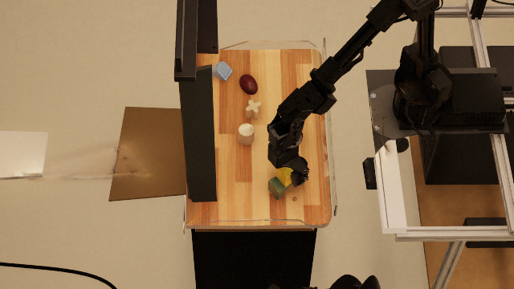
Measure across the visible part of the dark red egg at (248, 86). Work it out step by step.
Actual span: about 4.1 cm
Opposite edges: (248, 73), (248, 94)
Span in pixels = 94 - 73 = 21 px
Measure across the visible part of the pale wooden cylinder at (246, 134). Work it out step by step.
Actual span: about 4.0 cm
Opposite edges: (246, 123), (246, 145)
Span in pixels = 145 - 123 = 22 px
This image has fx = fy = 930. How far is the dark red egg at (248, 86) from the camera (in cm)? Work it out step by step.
Distance from the camera = focal length * actual span / span in pixels = 930 * 4.1 / 21 = 181.6 cm
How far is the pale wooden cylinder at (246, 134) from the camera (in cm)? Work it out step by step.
Distance from the camera = focal length * actual span / span in pixels = 930 * 4.0 / 22 = 169.1 cm
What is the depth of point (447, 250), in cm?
169.0
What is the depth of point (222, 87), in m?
1.78
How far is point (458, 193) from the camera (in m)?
2.08
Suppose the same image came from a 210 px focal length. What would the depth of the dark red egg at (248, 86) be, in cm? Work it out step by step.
Distance from the camera = focal length * actual span / span in pixels = 210 * 4.1 / 21 = 41.0 cm
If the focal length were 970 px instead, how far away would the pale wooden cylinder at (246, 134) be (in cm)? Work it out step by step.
Distance from the camera = focal length * actual span / span in pixels = 970 * 4.0 / 22 = 176.4 cm
